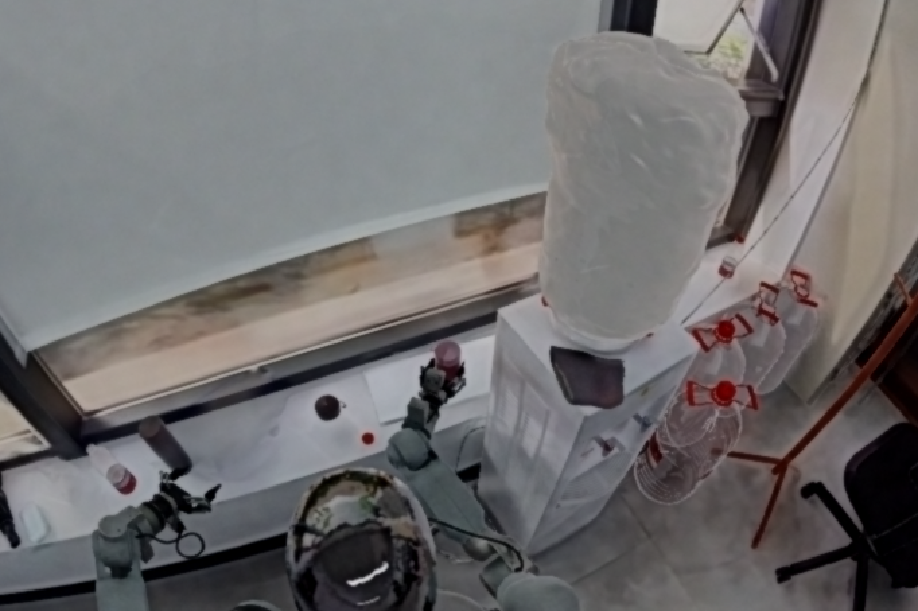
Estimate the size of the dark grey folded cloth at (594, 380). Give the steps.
True size: about 11.7 cm
Edges: (554, 373), (623, 385)
Apparent size = sqrt((623 - 554)^2 + (385 - 373)^2) = 70 px
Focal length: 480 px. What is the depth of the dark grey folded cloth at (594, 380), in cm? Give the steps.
Distance from the camera = focal length * true size / apparent size = 480 * 11.7 / 70 = 80.2 cm
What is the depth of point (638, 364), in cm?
80.4
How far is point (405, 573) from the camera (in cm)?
32.1
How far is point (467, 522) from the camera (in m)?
0.926
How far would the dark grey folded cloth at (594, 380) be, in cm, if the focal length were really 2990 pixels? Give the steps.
Distance from the camera = focal length * true size / apparent size = 2990 * 11.7 / 70 = 499.8 cm
